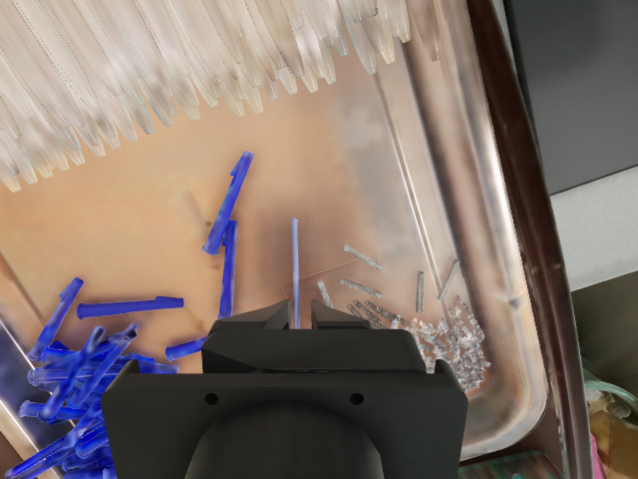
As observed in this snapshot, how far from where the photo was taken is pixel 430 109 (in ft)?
0.612

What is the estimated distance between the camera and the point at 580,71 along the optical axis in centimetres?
36.1

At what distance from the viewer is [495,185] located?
0.581ft

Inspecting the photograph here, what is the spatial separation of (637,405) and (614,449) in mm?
83

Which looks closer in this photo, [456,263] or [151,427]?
[151,427]

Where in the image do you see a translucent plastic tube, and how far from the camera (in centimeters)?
[38,15], 14.9 centimeters

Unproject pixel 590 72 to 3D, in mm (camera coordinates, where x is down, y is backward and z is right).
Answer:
(-155, -361, 252)

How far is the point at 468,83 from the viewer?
0.164 metres

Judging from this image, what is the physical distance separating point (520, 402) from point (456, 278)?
0.080m

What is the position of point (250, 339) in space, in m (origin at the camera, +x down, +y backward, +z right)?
(0.033, -0.128, -0.022)

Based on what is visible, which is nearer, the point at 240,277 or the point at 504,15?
the point at 240,277

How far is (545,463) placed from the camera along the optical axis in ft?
0.798

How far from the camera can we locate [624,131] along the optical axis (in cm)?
37.8

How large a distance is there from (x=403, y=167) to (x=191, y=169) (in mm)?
106

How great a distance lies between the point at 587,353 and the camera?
705 millimetres

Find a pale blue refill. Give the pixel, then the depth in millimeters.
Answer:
(297, 325), 219 millimeters

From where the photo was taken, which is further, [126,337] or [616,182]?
[616,182]

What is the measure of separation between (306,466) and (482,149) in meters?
0.145

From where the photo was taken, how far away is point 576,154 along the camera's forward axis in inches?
15.14
